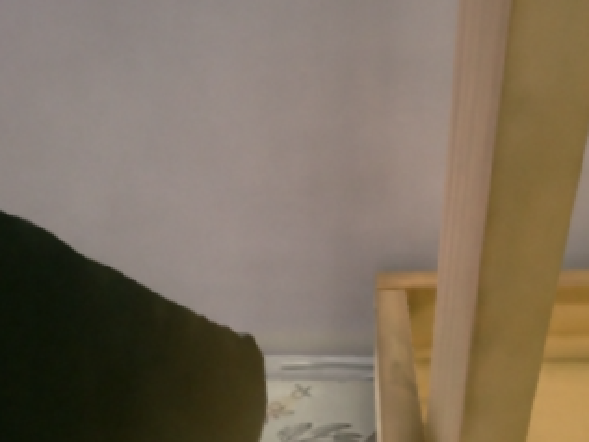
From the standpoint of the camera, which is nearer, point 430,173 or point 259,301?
point 430,173

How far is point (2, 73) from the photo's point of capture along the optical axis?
0.269 meters

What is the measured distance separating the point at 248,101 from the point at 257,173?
1.42 inches

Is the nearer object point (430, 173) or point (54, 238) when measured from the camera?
point (54, 238)

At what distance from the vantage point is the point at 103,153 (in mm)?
281

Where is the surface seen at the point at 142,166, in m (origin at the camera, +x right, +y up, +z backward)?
(-0.074, 0.027, -0.281)

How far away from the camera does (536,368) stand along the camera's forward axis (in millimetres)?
109

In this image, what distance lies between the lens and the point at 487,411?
0.116 metres

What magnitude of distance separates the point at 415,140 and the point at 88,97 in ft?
0.505

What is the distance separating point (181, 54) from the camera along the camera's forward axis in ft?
0.828

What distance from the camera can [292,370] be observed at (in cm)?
30.7

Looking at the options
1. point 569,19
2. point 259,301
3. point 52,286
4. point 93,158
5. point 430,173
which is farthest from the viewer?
point 259,301

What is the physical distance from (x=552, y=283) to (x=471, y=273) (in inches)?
0.63

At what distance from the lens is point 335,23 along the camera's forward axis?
0.774 ft

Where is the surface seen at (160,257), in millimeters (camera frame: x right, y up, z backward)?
(-71, -20, -305)

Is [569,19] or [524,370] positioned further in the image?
[524,370]

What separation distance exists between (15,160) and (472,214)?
25.3cm

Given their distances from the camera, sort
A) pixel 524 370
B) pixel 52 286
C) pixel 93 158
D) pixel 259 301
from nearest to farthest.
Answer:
1. pixel 52 286
2. pixel 524 370
3. pixel 93 158
4. pixel 259 301

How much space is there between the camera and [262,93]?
255 mm

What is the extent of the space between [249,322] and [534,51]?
25.9 centimetres

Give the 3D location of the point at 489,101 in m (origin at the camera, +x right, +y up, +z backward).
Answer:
(0.034, 0.021, -0.092)

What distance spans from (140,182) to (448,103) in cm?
15.7

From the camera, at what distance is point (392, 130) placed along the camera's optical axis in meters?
0.254
